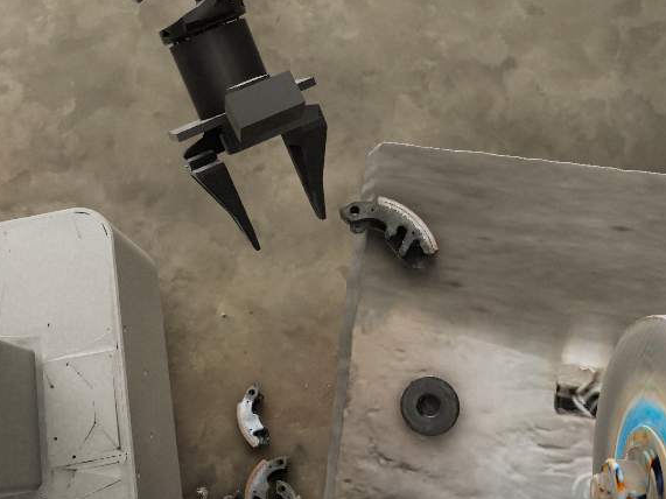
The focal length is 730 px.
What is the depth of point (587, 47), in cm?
119.7
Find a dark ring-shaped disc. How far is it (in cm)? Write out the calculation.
Location: (435, 416)
Endpoints: (429, 375), (429, 435)
Size in the image = 435 - 375 = 60 px
Physical size ~ 4.6 cm
Distance = focal length * physical size / size in the image = 730 * 4.6 / 60 = 56.0 cm
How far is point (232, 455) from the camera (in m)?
1.053
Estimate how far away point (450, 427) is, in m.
0.569
